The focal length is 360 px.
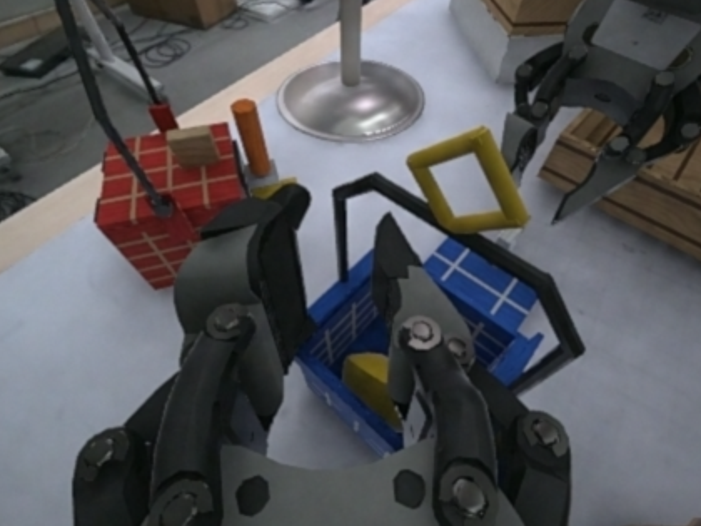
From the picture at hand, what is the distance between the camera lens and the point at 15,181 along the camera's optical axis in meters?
1.22

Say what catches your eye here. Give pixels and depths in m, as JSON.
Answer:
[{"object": "steel stand", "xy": [311, 102], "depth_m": 0.332}, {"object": "white box", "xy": [489, 50], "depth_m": 0.371}, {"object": "blue basket", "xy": [508, 356], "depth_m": 0.135}, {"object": "peg", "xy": [257, 144], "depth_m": 0.200}, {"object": "red basket", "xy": [147, 196], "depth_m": 0.170}]

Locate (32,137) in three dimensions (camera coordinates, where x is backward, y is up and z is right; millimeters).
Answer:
(-1350, 470, -1185)

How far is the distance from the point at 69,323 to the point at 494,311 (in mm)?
258

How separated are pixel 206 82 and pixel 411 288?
1.79 meters

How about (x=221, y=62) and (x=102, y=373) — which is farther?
(x=221, y=62)

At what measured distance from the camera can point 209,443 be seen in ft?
0.20

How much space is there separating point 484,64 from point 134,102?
1574 millimetres

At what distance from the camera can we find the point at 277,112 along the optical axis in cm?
34.2

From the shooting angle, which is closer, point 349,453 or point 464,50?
point 349,453

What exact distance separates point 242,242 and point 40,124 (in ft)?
6.03

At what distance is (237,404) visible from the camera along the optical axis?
7.2cm

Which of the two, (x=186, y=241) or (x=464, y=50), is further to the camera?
(x=464, y=50)

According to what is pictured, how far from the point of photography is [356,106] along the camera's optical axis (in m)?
0.33

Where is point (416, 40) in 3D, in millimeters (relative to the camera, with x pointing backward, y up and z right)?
(-425, 273, 82)

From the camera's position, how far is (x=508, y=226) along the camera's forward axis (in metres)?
0.07

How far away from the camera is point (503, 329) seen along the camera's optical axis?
15.1 cm

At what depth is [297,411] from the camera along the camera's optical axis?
19.1cm
